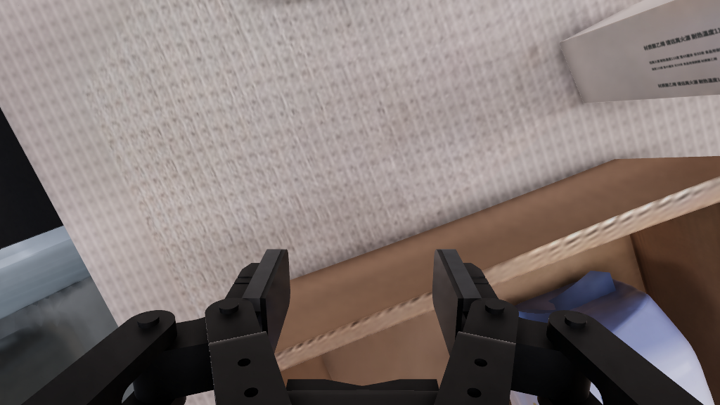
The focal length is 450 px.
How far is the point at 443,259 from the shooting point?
149mm

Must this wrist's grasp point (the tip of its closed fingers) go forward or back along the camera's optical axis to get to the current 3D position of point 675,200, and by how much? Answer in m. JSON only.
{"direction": "forward", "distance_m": 0.043}

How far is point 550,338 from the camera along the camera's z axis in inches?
4.37

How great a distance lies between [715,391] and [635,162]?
6.32 inches

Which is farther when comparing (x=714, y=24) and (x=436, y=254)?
(x=714, y=24)

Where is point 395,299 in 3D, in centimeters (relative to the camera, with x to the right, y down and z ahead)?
(1.7, 4.6, 21.8)

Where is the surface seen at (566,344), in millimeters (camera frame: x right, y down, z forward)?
(48, 33, 105)

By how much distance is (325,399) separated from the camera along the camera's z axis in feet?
0.29

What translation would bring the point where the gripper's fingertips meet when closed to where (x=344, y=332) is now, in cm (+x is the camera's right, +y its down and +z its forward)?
(-0.8, 3.4, 5.2)

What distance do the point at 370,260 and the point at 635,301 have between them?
0.15 metres

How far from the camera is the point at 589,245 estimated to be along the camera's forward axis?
205 millimetres

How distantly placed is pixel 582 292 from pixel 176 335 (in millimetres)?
267

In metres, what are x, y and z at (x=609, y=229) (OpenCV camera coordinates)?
(0.112, 0.012, 0.204)

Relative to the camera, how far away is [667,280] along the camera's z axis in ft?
0.98

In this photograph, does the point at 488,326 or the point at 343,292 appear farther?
the point at 343,292

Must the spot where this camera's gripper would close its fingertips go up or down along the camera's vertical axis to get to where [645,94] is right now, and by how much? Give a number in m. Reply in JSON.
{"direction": "up", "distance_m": 0.083}

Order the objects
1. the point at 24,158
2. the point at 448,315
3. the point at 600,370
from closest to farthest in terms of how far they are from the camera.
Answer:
the point at 600,370 → the point at 448,315 → the point at 24,158

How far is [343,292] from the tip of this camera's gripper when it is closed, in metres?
0.10

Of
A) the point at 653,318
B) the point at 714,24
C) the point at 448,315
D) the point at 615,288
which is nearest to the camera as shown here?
the point at 448,315

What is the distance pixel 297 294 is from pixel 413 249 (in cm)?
7.9

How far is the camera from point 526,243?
0.715ft

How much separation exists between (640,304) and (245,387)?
9.55 inches

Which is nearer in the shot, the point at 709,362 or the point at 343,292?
the point at 343,292

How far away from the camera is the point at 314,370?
304 millimetres

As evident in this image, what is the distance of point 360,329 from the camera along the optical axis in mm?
211

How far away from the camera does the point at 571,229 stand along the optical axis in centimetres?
21.2

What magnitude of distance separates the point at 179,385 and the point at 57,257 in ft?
2.30
